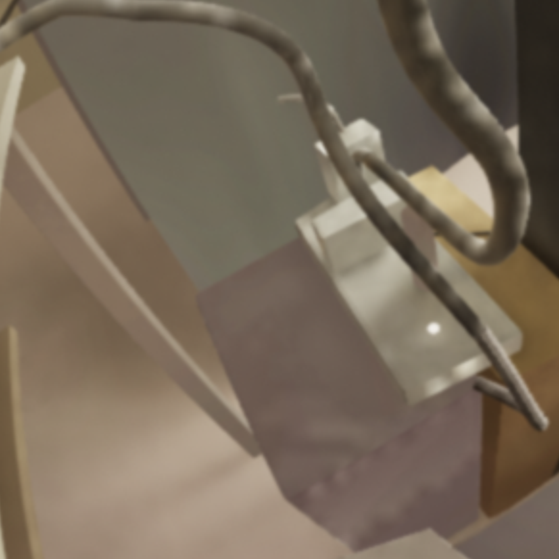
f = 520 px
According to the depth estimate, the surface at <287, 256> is 18.9 inches from the camera.
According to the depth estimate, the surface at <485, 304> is 13.7 inches from the camera.
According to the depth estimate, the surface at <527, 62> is 11.3 inches from the camera.
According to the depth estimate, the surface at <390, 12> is 3.2 inches from the camera.
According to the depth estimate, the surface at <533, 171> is 13.6 inches from the camera.
